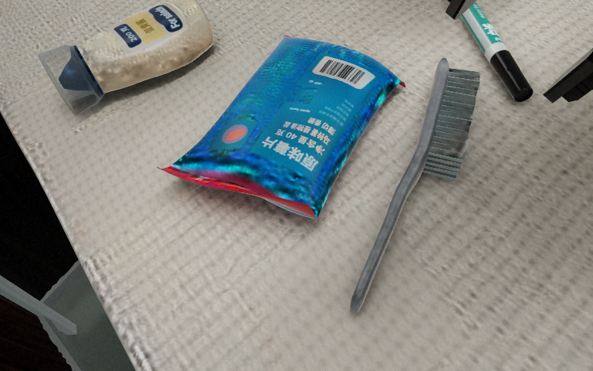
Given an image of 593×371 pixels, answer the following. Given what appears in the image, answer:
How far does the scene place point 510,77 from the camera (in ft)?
1.184

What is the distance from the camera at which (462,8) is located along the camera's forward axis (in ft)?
0.833

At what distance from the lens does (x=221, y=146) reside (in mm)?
340

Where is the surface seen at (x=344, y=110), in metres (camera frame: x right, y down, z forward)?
(0.034, -0.053, 0.339)

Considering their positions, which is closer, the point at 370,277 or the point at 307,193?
the point at 370,277

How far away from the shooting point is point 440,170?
327 mm

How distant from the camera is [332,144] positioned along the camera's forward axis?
32.6 cm

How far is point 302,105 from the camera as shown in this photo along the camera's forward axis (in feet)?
1.134

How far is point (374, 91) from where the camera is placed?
0.358 meters

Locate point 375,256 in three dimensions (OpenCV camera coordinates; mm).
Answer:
(47, 42, 281)

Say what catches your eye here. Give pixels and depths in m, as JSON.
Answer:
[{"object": "cream mayonnaise bottle", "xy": [154, 44], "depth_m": 0.413}, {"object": "grey brush", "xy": [445, 157], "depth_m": 0.314}, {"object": "black marker cap", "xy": [517, 83], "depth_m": 0.355}, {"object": "blue bag", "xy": [261, 156], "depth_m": 0.323}]

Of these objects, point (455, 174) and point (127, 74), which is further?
point (127, 74)

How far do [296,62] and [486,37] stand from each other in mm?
157

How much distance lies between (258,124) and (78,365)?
77.5cm

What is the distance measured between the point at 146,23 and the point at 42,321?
78.1 cm

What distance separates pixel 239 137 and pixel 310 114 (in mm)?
52

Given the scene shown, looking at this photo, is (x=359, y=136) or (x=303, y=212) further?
(x=359, y=136)

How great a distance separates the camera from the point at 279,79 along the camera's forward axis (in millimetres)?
364
